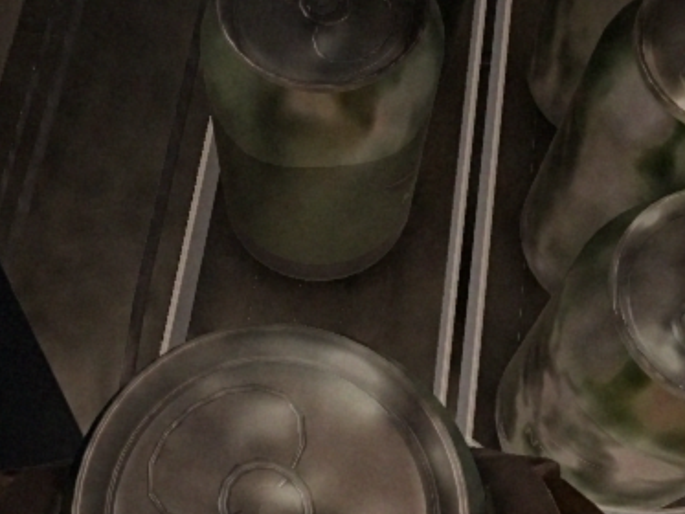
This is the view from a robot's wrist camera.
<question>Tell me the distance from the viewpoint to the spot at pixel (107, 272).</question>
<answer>approximately 435 millimetres</answer>
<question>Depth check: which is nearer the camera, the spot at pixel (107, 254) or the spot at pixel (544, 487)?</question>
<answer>the spot at pixel (544, 487)</answer>
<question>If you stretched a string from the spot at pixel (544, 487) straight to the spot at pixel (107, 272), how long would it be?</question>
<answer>approximately 307 millimetres</answer>
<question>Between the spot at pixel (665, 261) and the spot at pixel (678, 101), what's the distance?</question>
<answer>approximately 43 millimetres</answer>
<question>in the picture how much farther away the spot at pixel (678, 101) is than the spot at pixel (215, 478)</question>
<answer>approximately 111 millimetres</answer>
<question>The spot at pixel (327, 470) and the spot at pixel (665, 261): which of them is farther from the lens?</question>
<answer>the spot at pixel (665, 261)</answer>
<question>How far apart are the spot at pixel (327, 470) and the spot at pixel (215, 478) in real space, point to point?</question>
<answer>approximately 16 millimetres</answer>
